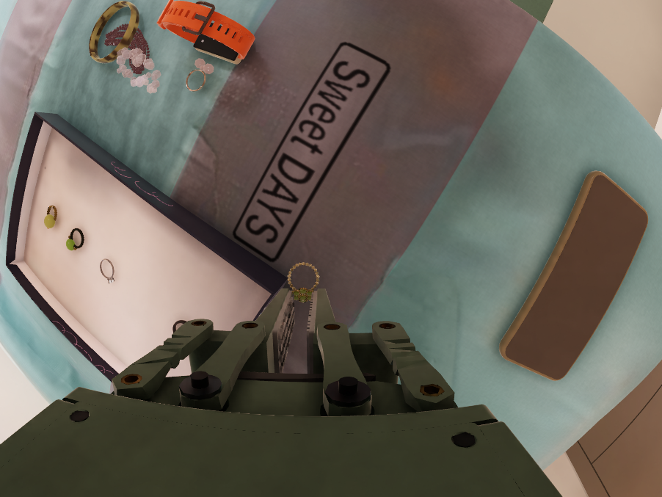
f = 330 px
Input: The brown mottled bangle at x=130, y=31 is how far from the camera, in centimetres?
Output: 20.7 cm
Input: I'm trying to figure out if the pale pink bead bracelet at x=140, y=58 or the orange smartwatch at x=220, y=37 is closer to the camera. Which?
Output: the orange smartwatch
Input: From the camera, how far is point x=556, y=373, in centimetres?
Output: 21.6 cm
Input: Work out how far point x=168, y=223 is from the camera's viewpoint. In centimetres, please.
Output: 24.7 cm
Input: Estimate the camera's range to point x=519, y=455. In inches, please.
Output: 1.6 in
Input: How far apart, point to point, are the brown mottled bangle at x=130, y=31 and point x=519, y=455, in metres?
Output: 0.342 m
